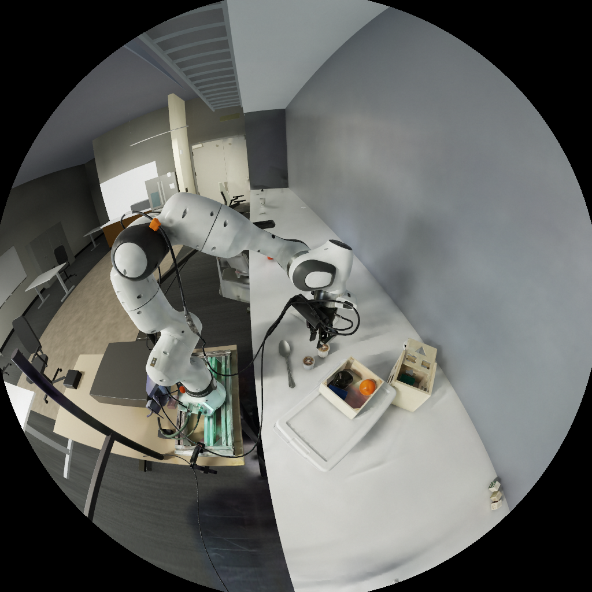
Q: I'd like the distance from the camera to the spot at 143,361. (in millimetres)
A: 813 mm.
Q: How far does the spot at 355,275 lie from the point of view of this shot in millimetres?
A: Looks like 1274 mm.
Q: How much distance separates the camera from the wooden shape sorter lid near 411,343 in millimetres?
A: Maybe 691 mm.
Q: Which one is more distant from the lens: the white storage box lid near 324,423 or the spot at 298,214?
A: Looks like the spot at 298,214.
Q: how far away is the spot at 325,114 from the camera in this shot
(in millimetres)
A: It's roughly 1359 mm from the lens.
